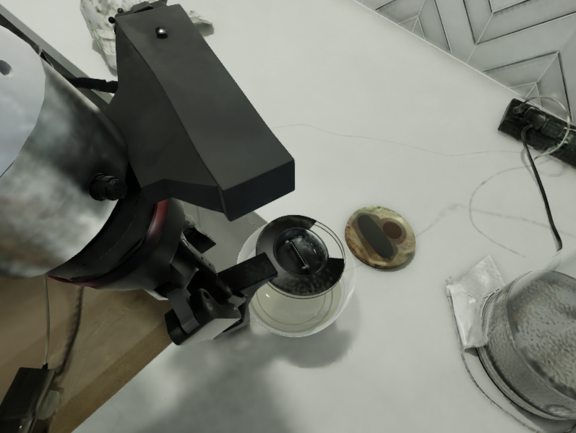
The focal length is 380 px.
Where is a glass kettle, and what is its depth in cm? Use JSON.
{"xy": [567, 308], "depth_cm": 33.4}
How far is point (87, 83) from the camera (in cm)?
28.3
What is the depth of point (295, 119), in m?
0.64
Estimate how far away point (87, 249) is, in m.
0.17
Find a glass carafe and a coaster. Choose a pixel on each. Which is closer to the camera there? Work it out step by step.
Glass carafe: pixel (314, 281), depth ≈ 35.5 cm
Coaster: pixel (363, 236), depth ≈ 51.0 cm
Comparison: 35.5 < 51.0
Closer to the camera: glass carafe
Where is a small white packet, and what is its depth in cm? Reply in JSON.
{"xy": [467, 315], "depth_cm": 46.8}
